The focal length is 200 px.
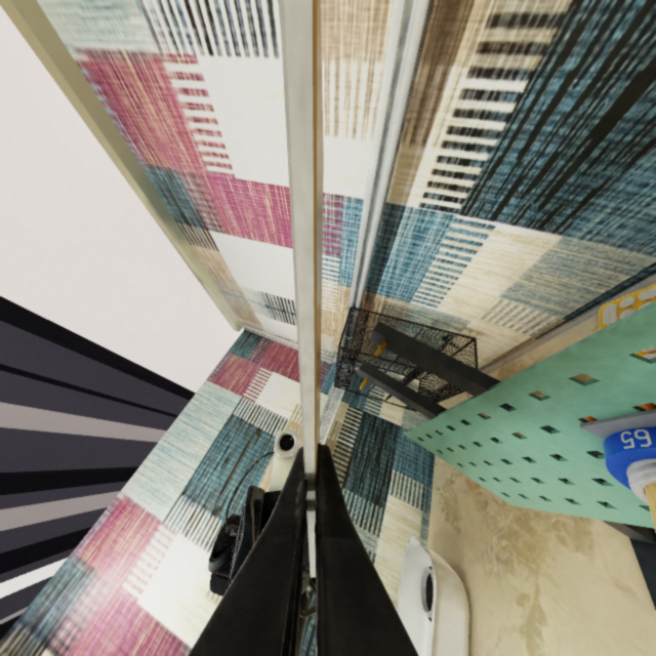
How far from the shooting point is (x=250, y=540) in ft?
0.57

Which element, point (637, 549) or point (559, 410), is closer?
point (559, 410)

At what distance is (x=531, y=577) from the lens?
0.27 meters

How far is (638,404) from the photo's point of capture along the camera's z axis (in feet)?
0.36

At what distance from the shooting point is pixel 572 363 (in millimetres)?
116

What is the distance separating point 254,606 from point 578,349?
173mm

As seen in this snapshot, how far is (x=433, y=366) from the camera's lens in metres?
0.18

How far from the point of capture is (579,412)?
0.437 ft

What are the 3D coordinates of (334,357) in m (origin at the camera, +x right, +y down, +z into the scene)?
(0.029, 0.126, 0.850)

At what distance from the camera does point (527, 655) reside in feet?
0.82

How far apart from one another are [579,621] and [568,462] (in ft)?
0.73

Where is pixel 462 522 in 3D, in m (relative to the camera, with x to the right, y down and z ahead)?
(0.289, 0.416, 0.423)

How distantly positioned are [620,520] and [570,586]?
0.14 m

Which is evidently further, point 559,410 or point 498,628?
point 498,628

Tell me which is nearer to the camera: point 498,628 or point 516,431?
point 516,431

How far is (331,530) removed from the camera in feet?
0.17

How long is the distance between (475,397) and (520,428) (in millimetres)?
44
